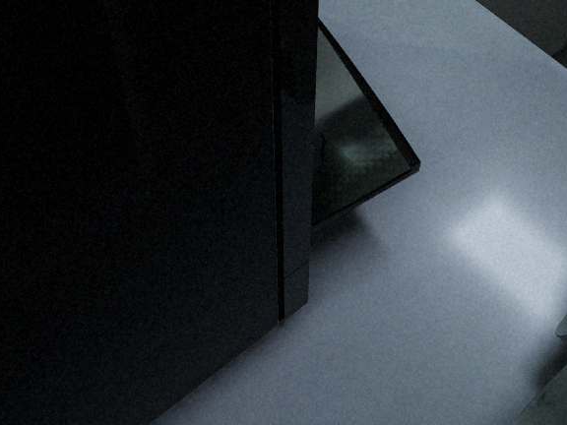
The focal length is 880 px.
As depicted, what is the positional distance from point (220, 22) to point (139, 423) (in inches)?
6.90

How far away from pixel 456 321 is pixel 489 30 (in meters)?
0.159

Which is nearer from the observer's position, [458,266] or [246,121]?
[246,121]

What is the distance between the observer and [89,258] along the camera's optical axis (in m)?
0.220

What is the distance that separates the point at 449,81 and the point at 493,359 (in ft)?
0.459

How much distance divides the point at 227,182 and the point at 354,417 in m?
0.128

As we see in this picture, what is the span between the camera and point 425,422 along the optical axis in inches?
12.83

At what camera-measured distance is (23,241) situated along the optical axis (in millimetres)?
196

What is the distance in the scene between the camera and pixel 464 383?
334mm

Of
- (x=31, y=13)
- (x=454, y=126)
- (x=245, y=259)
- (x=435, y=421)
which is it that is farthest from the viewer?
(x=454, y=126)

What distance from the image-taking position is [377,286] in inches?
14.03

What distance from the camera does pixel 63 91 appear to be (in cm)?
17.2

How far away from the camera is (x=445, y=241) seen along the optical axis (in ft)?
1.204

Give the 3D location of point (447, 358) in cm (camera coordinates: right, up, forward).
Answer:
(6.3, -5.6, 33.9)

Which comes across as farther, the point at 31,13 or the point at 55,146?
the point at 55,146

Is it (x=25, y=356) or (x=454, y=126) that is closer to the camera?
(x=25, y=356)

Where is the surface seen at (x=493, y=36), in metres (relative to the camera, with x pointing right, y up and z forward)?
(0.102, 0.085, 0.427)

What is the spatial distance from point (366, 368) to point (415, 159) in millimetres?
83

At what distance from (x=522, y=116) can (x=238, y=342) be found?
17.2 centimetres

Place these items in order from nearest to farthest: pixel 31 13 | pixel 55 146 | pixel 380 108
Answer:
pixel 31 13 < pixel 55 146 < pixel 380 108

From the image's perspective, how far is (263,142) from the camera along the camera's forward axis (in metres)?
0.239

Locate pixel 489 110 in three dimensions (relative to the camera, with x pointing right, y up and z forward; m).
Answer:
(0.095, 0.047, 0.403)

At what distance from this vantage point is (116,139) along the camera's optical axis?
0.194 metres
